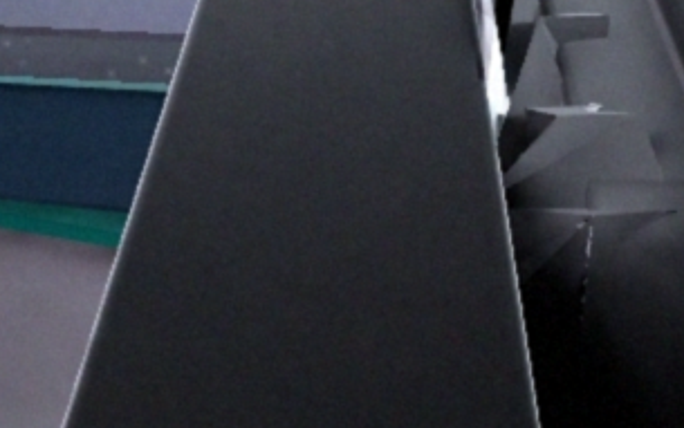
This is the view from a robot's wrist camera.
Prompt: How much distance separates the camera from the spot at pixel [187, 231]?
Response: The camera is 3.5 centimetres from the spot at pixel [187, 231].

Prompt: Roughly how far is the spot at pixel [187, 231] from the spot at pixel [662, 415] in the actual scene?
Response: About 1.3 centimetres apart.

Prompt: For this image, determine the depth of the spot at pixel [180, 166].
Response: Depth: 3.8 centimetres.

